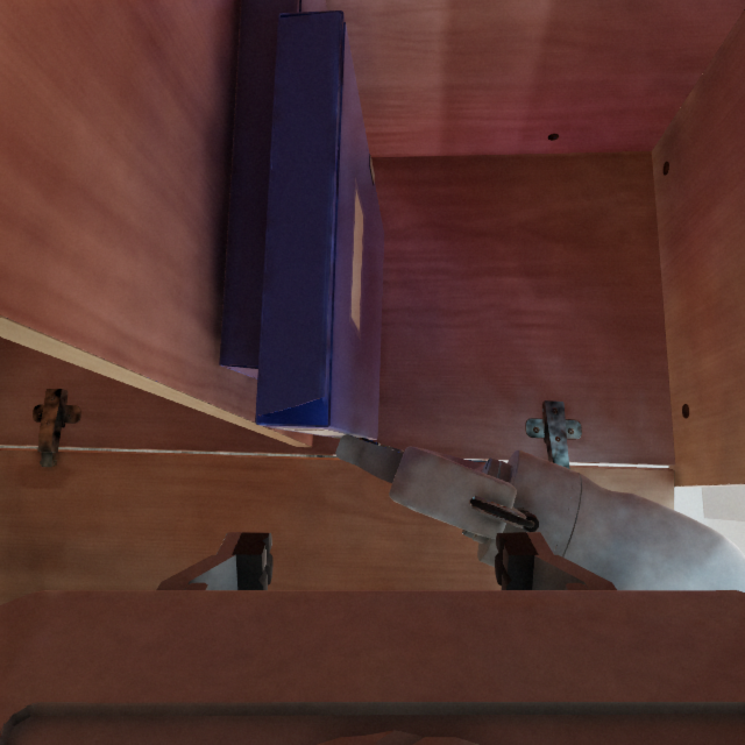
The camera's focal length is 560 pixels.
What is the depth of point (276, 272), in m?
0.301
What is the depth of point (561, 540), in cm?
37.6
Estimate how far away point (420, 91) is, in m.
0.589
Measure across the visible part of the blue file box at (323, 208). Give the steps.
Physical size ≈ 28.9 cm
Edges: (316, 435), (330, 10)
Size in pixels = sqrt((330 - 316)^2 + (435 - 10)^2) = 425 px
